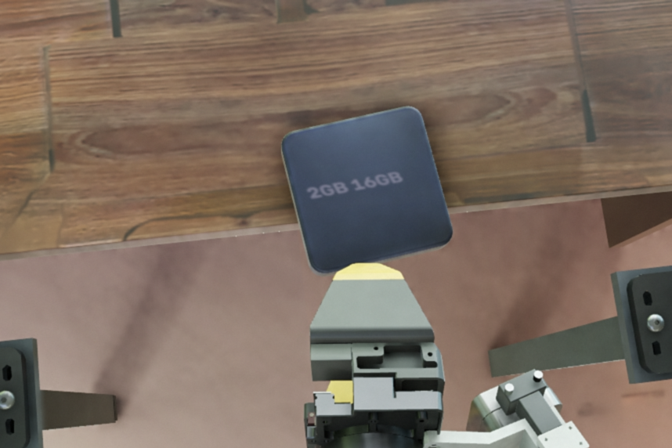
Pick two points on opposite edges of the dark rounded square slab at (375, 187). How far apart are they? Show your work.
Actual size ≈ 10.5 cm
Edges: (294, 208), (437, 172)
Size in pixels = √((437 − 294)² + (208 − 172)²) = 147 px
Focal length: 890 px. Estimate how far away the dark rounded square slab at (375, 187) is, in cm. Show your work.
Distance from the camera = focal length × actual size ÷ size in pixels = 890 × 10.5 ÷ 147 = 63.6 cm
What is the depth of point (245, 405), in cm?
137.3
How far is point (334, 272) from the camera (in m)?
0.625
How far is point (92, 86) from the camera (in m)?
0.649
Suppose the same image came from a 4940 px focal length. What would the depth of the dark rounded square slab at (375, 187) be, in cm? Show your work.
Distance from the camera = focal length × actual size ÷ size in pixels = 4940 × 10.5 ÷ 147 = 352.9 cm
